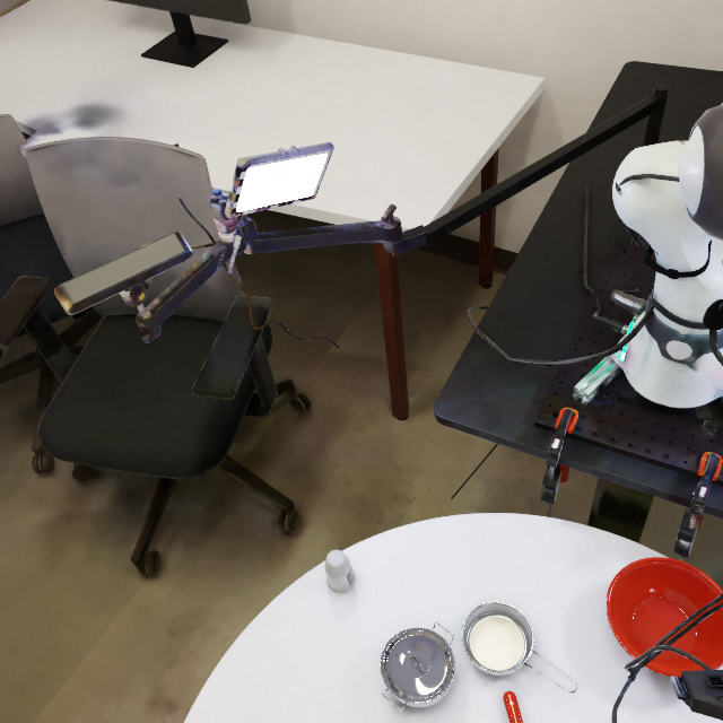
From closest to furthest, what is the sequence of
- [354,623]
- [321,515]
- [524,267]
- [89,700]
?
[354,623], [524,267], [89,700], [321,515]

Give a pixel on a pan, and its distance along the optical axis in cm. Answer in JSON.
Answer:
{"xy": [502, 639], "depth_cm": 104.0}

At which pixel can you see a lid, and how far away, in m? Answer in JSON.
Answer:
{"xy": [426, 656], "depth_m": 0.999}

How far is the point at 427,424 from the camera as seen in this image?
7.236 feet

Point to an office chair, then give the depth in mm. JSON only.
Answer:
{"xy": [179, 397], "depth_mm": 1806}

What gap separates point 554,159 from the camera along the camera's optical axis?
1230mm

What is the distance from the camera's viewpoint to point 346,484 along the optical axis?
6.886 ft

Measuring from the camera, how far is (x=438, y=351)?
7.839 ft

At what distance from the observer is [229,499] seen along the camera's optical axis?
2.106 metres

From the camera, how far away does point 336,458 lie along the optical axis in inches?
85.07

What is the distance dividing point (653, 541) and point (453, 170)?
3.480ft

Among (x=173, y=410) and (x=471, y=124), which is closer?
(x=173, y=410)

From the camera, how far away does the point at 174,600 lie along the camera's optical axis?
1922 millimetres

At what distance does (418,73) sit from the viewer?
210.1 centimetres

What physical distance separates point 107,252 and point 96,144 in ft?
0.945

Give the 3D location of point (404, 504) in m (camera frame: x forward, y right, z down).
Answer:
(2.036, 0.119, 0.392)

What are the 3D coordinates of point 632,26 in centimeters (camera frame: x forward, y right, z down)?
(180.5, 65.8, -81.5)

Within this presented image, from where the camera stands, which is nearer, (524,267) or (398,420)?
(524,267)

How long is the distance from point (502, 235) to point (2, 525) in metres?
1.785

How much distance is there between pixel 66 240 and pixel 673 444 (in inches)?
55.89

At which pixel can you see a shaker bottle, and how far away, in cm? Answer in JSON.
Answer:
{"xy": [346, 574], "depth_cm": 108.1}
